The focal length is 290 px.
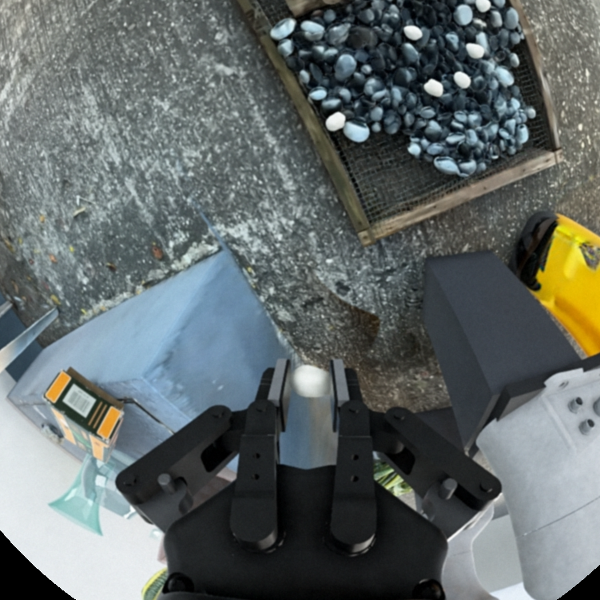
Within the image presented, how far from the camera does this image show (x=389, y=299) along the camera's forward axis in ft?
1.780

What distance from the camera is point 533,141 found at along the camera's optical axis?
320mm

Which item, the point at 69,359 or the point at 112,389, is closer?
the point at 112,389

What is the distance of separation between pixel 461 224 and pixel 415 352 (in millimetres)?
323

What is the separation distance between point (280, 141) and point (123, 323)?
1.405 feet

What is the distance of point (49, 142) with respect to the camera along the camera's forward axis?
38.8 centimetres

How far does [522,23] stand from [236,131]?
48.4 centimetres

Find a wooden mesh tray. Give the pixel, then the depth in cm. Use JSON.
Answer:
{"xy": [532, 60], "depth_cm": 20.1}

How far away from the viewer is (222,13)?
25.9 centimetres

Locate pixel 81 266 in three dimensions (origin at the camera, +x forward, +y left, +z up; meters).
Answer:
(0.578, 0.561, 0.064)

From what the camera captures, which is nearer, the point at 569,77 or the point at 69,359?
the point at 569,77

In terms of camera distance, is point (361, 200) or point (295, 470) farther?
point (361, 200)

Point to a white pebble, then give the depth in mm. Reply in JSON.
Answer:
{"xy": [310, 377], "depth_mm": 145}

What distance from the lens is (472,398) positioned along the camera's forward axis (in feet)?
0.975

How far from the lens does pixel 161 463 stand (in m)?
0.084

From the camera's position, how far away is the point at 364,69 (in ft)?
0.877

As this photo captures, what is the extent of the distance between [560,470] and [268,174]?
1.778 ft

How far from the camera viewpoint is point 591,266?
0.266m

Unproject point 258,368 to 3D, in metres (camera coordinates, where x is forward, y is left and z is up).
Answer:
(0.491, 0.073, -0.121)
